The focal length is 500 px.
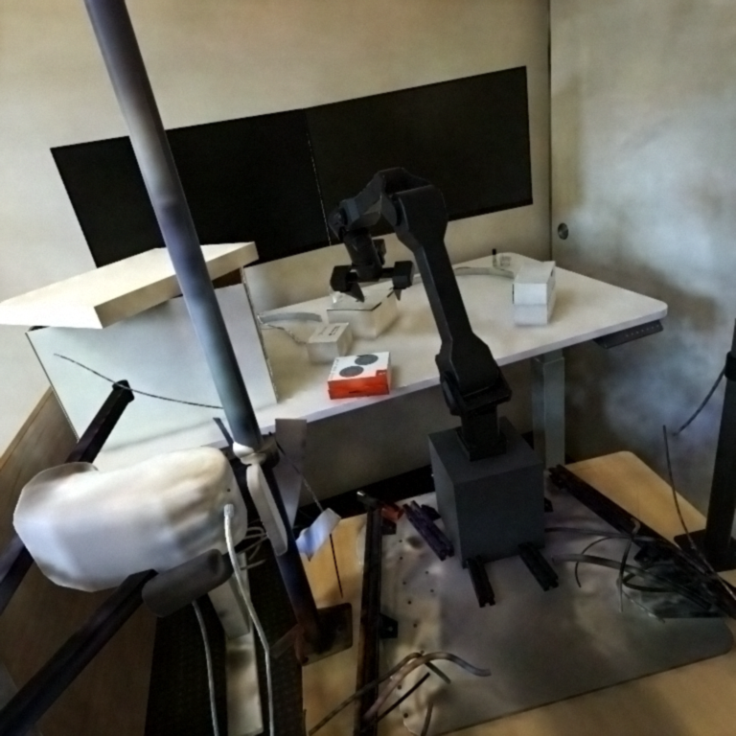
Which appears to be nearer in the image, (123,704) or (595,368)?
(123,704)

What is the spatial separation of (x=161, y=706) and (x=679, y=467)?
1712 mm

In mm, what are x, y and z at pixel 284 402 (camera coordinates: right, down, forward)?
(-176, 71, 1046)

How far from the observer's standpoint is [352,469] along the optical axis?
199.3 centimetres

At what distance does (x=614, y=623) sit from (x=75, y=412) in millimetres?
966

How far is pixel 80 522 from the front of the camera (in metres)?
0.454

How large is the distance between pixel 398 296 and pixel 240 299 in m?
0.367

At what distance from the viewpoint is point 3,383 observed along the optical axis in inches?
59.42

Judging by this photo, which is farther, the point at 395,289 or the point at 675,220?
the point at 675,220

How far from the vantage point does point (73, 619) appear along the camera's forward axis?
0.975 metres

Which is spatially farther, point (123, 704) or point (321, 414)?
point (123, 704)

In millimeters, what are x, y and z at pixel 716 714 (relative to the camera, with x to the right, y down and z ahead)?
(404, 402, 579)

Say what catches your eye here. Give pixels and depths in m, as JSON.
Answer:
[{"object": "small white box", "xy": [320, 346], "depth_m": 1.169}]

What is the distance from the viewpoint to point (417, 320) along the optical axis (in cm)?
133.3

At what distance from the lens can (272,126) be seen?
4.265ft

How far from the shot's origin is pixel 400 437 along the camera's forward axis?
78.73 inches

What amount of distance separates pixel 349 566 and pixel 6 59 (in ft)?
4.739

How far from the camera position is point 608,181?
1.500 metres
